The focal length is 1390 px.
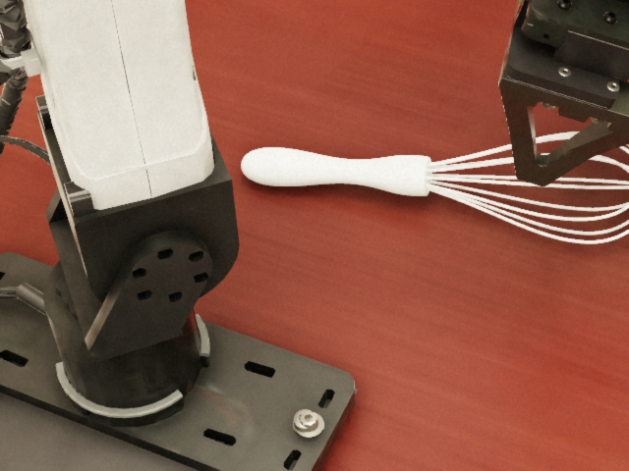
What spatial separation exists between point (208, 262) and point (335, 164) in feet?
0.599

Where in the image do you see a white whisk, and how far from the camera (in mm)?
(370, 174), 710 mm

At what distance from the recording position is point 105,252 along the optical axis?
1.756ft

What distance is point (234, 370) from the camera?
0.641 m

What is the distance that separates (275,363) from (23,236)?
0.168m

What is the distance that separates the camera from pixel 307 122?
766 mm

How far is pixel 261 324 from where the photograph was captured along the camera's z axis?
0.678m

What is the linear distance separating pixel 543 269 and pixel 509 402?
0.082m

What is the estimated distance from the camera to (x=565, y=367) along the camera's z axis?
650 mm

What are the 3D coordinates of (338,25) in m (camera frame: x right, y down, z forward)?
(0.014, -0.124, 0.817)

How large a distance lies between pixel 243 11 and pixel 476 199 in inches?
8.00

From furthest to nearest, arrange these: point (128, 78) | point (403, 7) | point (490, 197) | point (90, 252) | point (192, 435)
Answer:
point (403, 7) → point (490, 197) → point (192, 435) → point (90, 252) → point (128, 78)

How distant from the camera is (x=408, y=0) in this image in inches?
32.57

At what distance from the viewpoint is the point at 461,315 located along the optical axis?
2.210 feet

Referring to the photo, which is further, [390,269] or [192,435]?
[390,269]

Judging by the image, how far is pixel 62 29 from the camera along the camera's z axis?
18.34 inches

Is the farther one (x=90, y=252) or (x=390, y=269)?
(x=390, y=269)

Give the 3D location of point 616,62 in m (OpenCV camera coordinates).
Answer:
(0.120, -0.069, 0.553)
